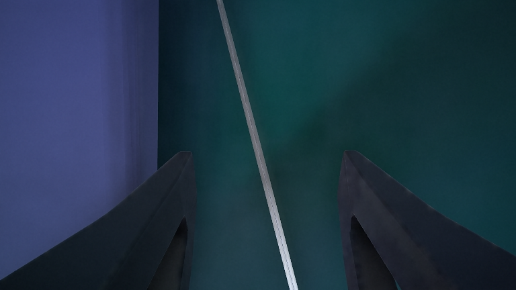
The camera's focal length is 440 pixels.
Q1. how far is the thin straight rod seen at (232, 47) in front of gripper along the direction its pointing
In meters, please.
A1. 0.013 m in the pointing direction.

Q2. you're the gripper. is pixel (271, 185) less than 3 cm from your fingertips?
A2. yes

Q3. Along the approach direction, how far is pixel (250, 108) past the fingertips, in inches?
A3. 0.4 in from the fingertips.

